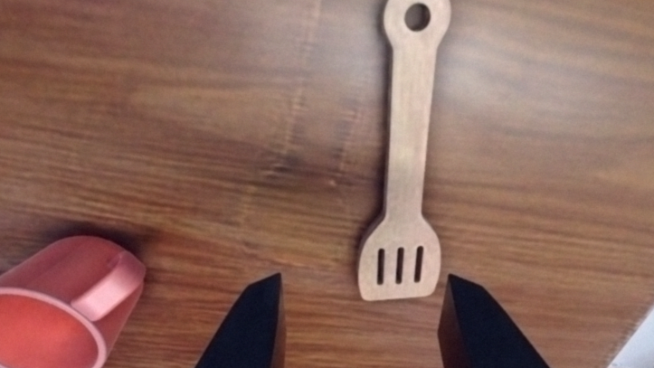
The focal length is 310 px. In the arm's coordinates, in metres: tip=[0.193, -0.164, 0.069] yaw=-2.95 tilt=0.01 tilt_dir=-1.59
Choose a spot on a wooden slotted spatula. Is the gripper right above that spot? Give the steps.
Wooden slotted spatula: pixel (400, 165)
Spot straight below the gripper: (350, 192)
Gap right in the image ≈ 0.021 m
Gap up in the image ≈ 0.019 m
Image right, in the arm's axes = (cos(yaw), sin(yaw)) = (cos(-2.95), sin(-2.95)) = (-0.982, -0.190)
Image up, in the arm's axes = (-sin(yaw), cos(yaw)) = (0.190, -0.982)
Move = gap right × image right + gap up × image up = 0.021 × (-0.982, -0.190) + 0.019 × (0.190, -0.982) = (-0.017, -0.023) m
Goal = tip + move = (0.193, -0.164) + (-0.017, -0.023) = (0.176, -0.187) m
Length of the move = √((-0.017)² + (-0.023)²) = 0.029 m
Lined up (within 0.02 m)? 0.029 ≥ 0.02, so no
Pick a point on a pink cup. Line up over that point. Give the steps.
Pink cup: pixel (33, 305)
Spot straight below the gripper: (350, 192)
Gap right in the image ≈ -0.159 m
Gap up in the image ≈ -0.054 m
Image right, in the arm's axes = (cos(yaw), sin(yaw)) = (cos(-2.95), sin(-2.95)) = (-0.982, -0.190)
Image up, in the arm's axes = (-sin(yaw), cos(yaw)) = (0.190, -0.982)
Move = gap right × image right + gap up × image up = -0.159 × (-0.982, -0.190) + (-0.054) × (0.190, -0.982) = (0.146, 0.083) m
Goal = tip + move = (0.193, -0.164) + (0.146, 0.083) = (0.339, -0.081) m
Length of the move = √(0.146² + 0.083²) = 0.168 m
Lined up before the move (within 0.02 m)? 0.168 ≥ 0.02, so no
